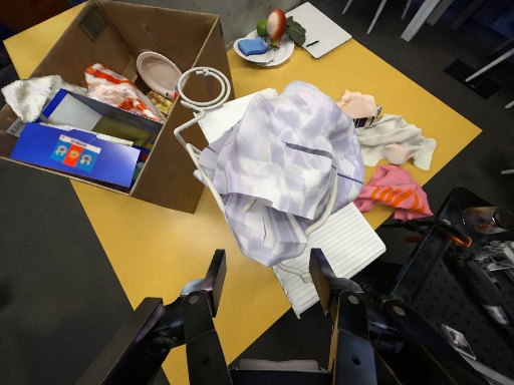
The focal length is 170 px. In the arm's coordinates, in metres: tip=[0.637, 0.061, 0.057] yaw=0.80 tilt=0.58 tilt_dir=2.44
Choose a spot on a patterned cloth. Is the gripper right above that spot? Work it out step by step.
Patterned cloth: at (280, 138)
Spot straight below the gripper: (266, 253)
Gap right in the picture ≈ 0.013 m
Gap up in the picture ≈ 0.097 m
Picture right, in the arm's axes = (cos(yaw), sin(yaw)) = (cos(0.80), sin(0.80)) = (0.697, 0.717)
Picture up, in the arm's axes = (-sin(yaw), cos(yaw)) = (-0.717, 0.697)
Move = gap right × picture right + gap up × picture up = 0.013 × (0.697, 0.717) + 0.097 × (-0.717, 0.697) = (-0.060, 0.077) m
New position = tip + move = (0.637, 0.061) + (-0.060, 0.077) = (0.577, 0.138) m
Distance to move = √((-0.060)² + 0.077²) = 0.098 m
Lined up (within 0.02 m)? 0.098 ≥ 0.02, so no
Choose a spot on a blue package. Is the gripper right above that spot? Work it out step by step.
Blue package: at (112, 152)
Spot straight below the gripper: (266, 253)
Gap right in the picture ≈ -0.300 m
Gap up in the picture ≈ 0.176 m
Picture right, in the arm's axes = (cos(yaw), sin(yaw)) = (cos(0.80), sin(0.80)) = (0.697, 0.717)
Picture up, in the arm's axes = (-sin(yaw), cos(yaw)) = (-0.717, 0.697)
Move = gap right × picture right + gap up × picture up = -0.300 × (0.697, 0.717) + 0.176 × (-0.717, 0.697) = (-0.335, -0.092) m
New position = tip + move = (0.637, 0.061) + (-0.335, -0.092) = (0.302, -0.031) m
Distance to move = √((-0.335)² + (-0.092)²) = 0.347 m
Lined up (within 0.02 m)? 0.347 ≥ 0.02, so no
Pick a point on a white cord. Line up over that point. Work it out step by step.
White cord: at (207, 73)
Spot straight below the gripper: (266, 253)
Gap right in the picture ≈ -0.109 m
Gap up in the picture ≈ 0.317 m
Picture right, in the arm's axes = (cos(yaw), sin(yaw)) = (cos(0.80), sin(0.80)) = (0.697, 0.717)
Picture up, in the arm's axes = (-sin(yaw), cos(yaw)) = (-0.717, 0.697)
Move = gap right × picture right + gap up × picture up = -0.109 × (0.697, 0.717) + 0.317 × (-0.717, 0.697) = (-0.303, 0.143) m
New position = tip + move = (0.637, 0.061) + (-0.303, 0.143) = (0.334, 0.204) m
Distance to move = √((-0.303)² + 0.143²) = 0.335 m
Already lined up (within 0.02 m)? 0.335 ≥ 0.02, so no
